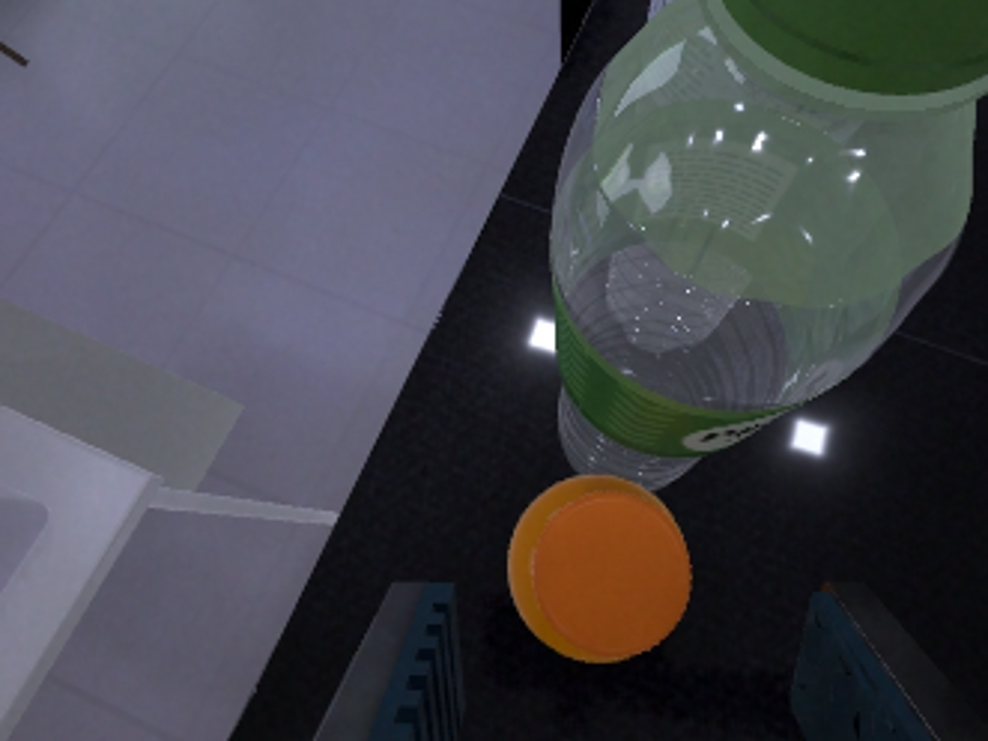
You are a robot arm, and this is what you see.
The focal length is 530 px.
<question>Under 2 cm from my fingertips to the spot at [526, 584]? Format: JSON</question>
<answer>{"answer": false}</answer>
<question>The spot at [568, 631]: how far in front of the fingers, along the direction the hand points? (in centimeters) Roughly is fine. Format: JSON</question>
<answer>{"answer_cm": 1}</answer>
